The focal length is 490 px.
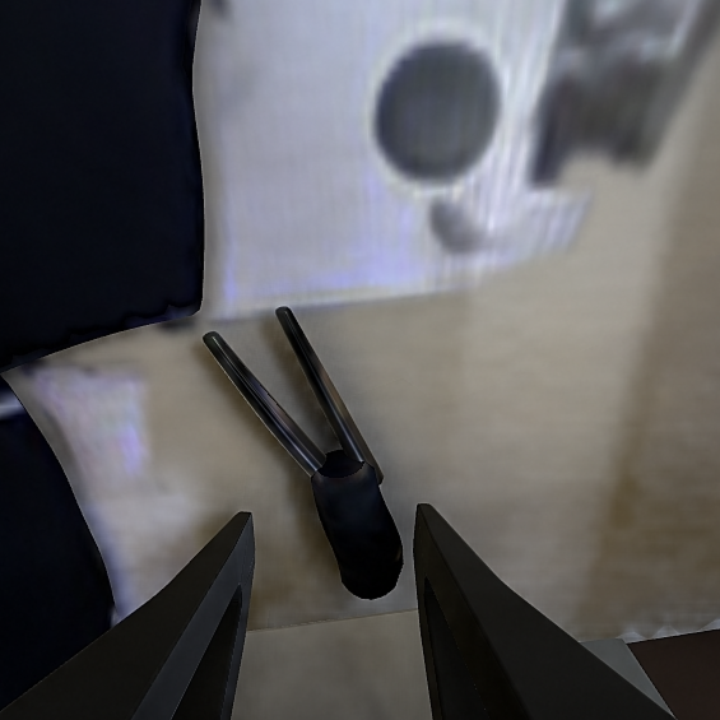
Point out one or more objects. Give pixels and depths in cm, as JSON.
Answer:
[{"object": "thread snips", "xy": [376, 572], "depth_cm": 11.4}]

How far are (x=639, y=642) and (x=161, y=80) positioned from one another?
207 mm

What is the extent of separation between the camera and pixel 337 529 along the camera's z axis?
0.11 meters

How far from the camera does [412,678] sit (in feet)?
0.41

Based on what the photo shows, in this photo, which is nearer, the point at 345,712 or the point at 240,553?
the point at 240,553

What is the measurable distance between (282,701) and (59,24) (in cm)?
14.3

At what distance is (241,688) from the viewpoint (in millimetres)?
122

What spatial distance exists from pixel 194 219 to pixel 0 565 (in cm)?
8.6

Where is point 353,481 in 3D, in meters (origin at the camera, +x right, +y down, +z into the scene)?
(-0.002, 0.026, 0.104)

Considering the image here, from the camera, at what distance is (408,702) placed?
0.12 m

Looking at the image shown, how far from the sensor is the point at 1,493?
3.93 inches

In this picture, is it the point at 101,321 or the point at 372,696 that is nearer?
the point at 101,321

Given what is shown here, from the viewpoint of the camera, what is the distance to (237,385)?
0.10 metres

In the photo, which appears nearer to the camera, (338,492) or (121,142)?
(121,142)

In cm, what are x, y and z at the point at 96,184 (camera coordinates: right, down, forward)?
(-4.4, -2.9, 7.9)

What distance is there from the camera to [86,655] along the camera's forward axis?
0.197ft

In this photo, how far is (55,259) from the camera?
0.08 m
